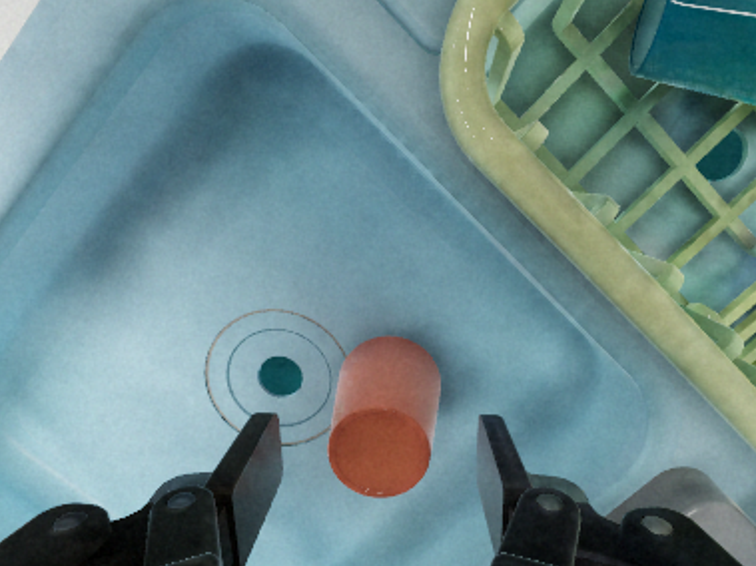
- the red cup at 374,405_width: 32 millimetres
